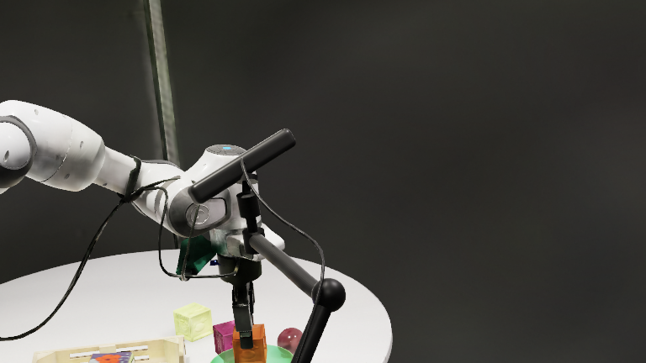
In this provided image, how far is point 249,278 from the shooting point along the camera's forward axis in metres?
2.408

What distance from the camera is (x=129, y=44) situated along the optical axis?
325.8 centimetres

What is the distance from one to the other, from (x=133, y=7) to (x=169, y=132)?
0.332 meters

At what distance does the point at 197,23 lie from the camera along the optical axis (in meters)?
3.289

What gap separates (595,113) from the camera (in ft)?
11.716

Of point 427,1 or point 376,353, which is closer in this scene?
point 376,353

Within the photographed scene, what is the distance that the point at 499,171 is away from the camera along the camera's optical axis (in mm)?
3566

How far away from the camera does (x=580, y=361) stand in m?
3.789

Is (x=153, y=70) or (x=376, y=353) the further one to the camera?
(x=153, y=70)

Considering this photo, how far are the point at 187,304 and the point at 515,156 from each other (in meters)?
1.015

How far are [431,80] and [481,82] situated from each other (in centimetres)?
12.7

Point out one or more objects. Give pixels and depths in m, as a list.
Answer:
- lime green block [190,321]: 2.777 m

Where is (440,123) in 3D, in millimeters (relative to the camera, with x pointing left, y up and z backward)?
(-287, 143, -3492)

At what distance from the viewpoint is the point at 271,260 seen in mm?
1952

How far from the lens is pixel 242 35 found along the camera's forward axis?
130.70 inches

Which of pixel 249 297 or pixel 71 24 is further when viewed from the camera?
pixel 71 24

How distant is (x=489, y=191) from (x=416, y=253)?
239 mm

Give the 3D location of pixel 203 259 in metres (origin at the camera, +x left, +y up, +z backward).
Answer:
(0.200, -0.130, -2.380)
